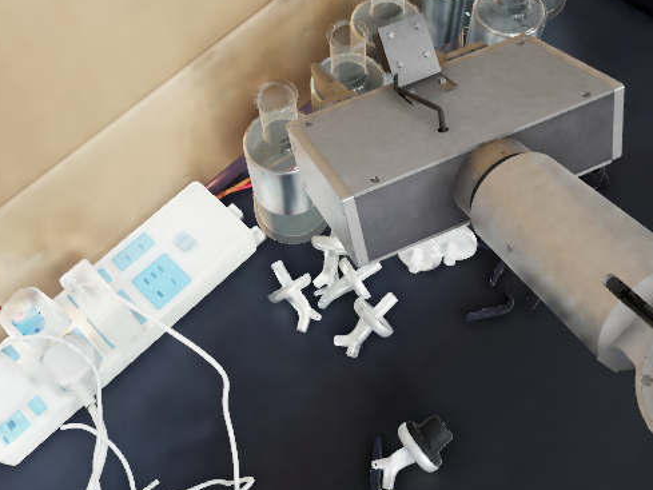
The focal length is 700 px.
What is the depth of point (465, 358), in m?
0.51
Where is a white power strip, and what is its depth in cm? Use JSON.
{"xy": [187, 250], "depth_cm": 52.8}
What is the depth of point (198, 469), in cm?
47.8
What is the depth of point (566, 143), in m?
0.34
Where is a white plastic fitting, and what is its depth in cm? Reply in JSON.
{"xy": [342, 285], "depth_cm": 51.9}
